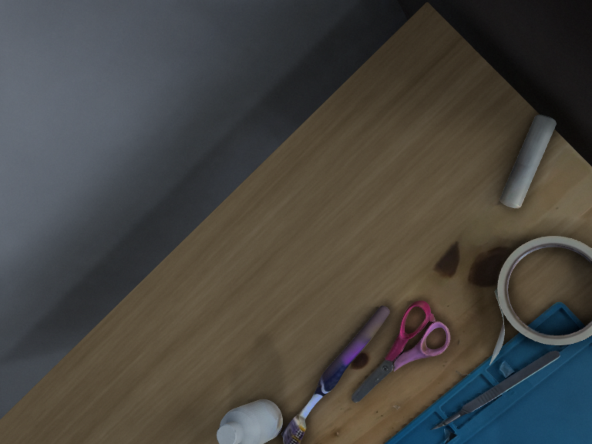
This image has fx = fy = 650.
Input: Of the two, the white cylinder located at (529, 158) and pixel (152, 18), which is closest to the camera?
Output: The white cylinder located at (529, 158)
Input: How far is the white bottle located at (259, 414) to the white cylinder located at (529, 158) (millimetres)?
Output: 365 millimetres
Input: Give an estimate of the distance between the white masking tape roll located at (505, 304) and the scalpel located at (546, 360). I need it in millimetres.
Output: 64 millimetres
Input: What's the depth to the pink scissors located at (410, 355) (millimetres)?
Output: 651 millimetres
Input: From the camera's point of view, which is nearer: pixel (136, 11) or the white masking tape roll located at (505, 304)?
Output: The white masking tape roll located at (505, 304)
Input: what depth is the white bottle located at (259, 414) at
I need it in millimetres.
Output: 657 millimetres
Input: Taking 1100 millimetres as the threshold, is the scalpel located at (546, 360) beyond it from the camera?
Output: No
